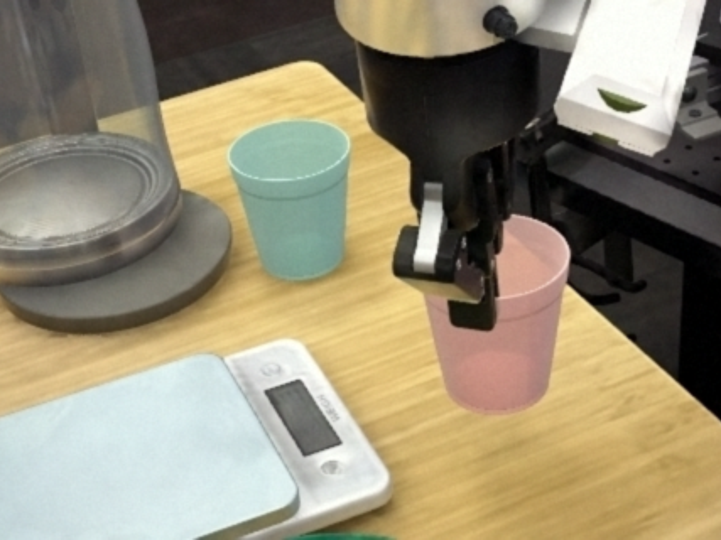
distance from the teal cup seen at (286, 233) to the spot at (156, 463) is roughly 8.0 inches
The estimated depth of the teal cup seen at (286, 233) from the camera is 37.0 inches.
The camera's distance to the spot at (401, 196) comes out to 41.1 inches.
When the spot at (625, 243) and the spot at (431, 486) are compared by distance to the camera, the closer is the spot at (431, 486).
